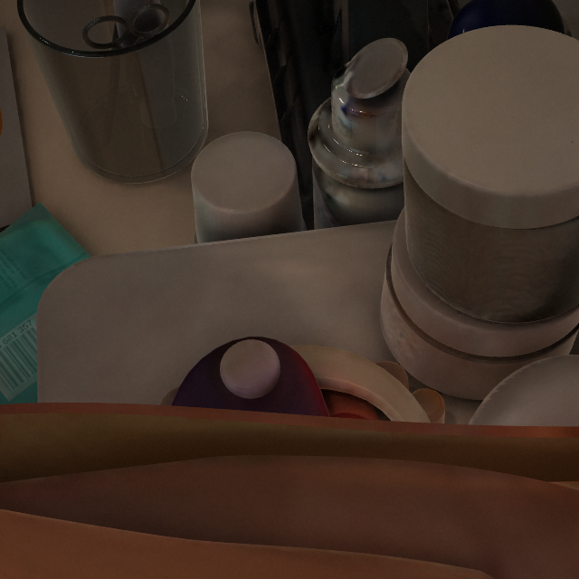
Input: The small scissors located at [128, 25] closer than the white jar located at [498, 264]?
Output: no
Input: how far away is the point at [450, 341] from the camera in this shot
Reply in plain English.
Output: 36.0 centimetres or so.
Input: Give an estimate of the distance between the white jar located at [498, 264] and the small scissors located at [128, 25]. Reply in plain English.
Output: They're about 22.7 centimetres apart.
